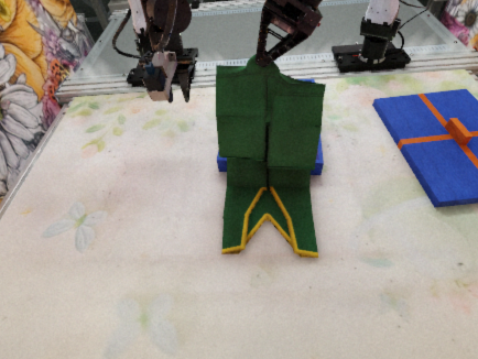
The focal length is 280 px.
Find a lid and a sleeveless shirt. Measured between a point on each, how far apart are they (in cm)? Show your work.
Lid: at (434, 148), depth ≈ 57.9 cm
Sleeveless shirt: at (268, 148), depth ≈ 46.5 cm
Offset in the image plane ≈ 35.0 cm
Depth offset = 57.9 - 46.5 = 11.4 cm
Straight-line distance = sqrt(offset in the image plane^2 + depth offset^2) = sqrt(35.0^2 + 11.4^2) = 36.8 cm
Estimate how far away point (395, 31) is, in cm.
69.9
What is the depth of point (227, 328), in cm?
41.4
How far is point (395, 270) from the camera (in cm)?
44.9
